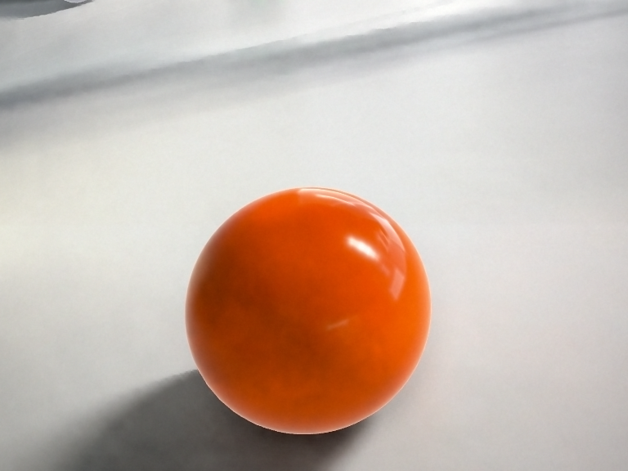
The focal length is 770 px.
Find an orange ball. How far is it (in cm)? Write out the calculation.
Location: (307, 275)
Endpoints: (184, 310), (431, 310)
Size in pixels = 431 - 184 = 247 px
Physical size ≈ 4.9 cm
Distance from the camera = focal length * physical size / size in pixels = 770 * 4.9 / 247 = 15.3 cm
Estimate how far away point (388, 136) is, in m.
0.290
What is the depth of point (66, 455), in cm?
17.6
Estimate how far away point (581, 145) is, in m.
0.253
